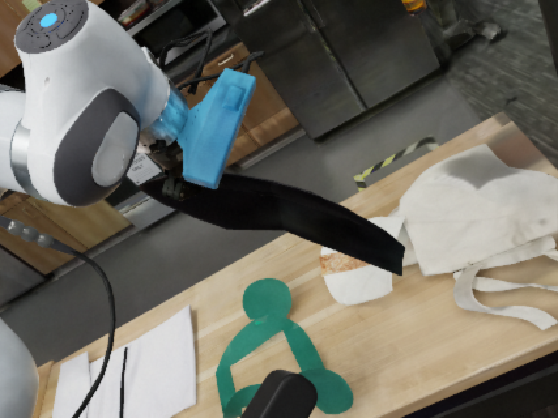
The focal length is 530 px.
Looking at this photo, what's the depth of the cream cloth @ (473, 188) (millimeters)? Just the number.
1106

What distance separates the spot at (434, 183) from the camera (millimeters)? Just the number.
1156

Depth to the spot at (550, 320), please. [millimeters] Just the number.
898

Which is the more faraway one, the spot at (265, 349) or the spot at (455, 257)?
spot at (265, 349)

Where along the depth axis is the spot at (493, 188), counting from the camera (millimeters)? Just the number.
1076

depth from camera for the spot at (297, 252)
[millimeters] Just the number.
1388

